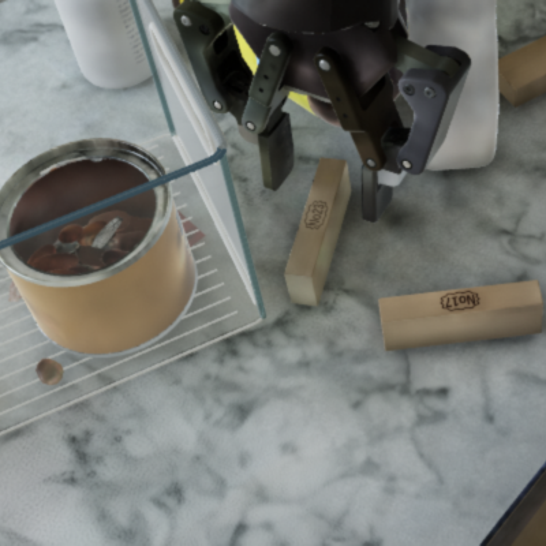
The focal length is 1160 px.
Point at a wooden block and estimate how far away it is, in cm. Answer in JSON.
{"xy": [422, 318], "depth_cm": 53.2}
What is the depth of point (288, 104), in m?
0.655
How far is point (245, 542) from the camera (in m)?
0.504
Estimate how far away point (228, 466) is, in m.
0.526
